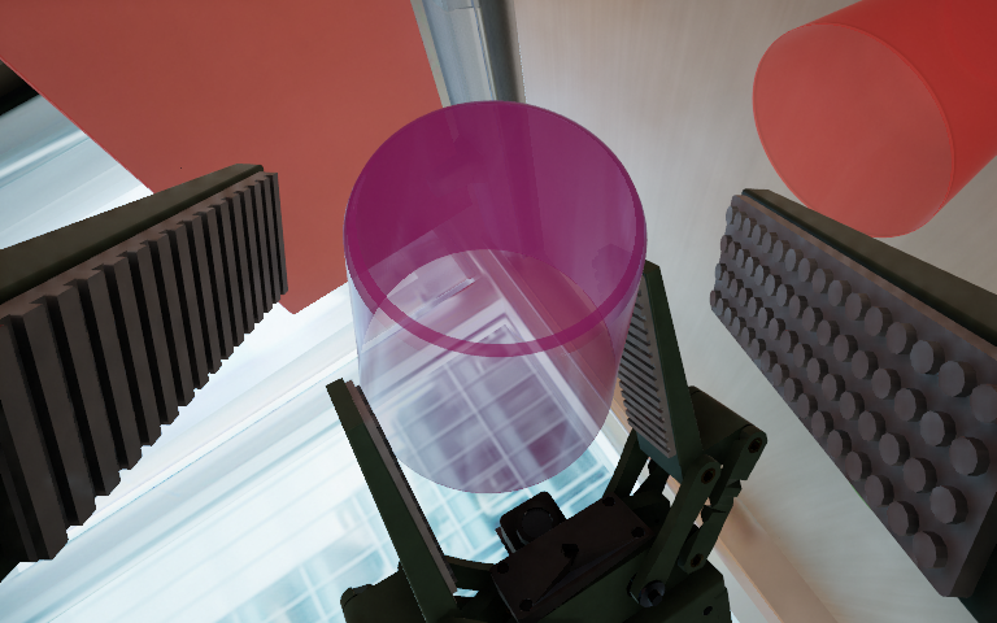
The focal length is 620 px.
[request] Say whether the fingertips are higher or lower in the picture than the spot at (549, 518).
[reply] In the picture, the fingertips appear higher than the spot at (549, 518).
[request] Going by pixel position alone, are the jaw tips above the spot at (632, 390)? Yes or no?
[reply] Yes.
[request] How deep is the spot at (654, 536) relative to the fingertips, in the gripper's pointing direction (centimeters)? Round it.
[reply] Estimated 5cm.
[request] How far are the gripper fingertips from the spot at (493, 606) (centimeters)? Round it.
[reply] Something like 15cm.
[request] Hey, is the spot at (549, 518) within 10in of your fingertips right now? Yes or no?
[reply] yes
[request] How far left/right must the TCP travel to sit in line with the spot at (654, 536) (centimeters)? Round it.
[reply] Should be 5cm right.
